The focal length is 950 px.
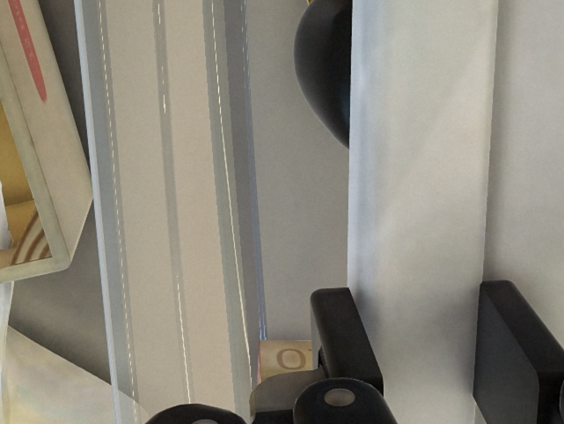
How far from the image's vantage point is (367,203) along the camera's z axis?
0.159 meters

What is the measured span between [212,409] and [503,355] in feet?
0.176

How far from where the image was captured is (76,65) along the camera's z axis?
29.9cm

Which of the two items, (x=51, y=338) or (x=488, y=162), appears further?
(x=51, y=338)

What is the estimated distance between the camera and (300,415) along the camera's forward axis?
12.1cm

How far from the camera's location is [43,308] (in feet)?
1.067

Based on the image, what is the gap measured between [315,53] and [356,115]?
0.333 ft

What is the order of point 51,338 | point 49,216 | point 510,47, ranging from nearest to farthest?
point 510,47 → point 49,216 → point 51,338

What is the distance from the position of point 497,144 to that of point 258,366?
184mm

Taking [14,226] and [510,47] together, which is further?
[14,226]

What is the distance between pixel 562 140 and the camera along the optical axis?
16.3 cm

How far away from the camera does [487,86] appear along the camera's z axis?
0.502ft

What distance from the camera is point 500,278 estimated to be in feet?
0.560

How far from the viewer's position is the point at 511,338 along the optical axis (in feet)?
0.481

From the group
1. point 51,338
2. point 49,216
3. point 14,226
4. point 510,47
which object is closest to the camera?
point 510,47

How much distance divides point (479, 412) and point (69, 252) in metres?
0.125

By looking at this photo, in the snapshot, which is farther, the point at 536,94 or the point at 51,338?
the point at 51,338

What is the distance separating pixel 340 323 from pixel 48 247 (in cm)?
12.6

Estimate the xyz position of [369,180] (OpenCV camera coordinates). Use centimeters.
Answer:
(1.4, -0.5, 15.8)

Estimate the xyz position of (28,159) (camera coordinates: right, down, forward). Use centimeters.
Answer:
(-6.6, -1.4, 24.5)

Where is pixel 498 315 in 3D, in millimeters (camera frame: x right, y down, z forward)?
(35, 17, 154)

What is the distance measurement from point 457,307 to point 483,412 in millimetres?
19

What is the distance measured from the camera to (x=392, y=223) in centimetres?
16.0
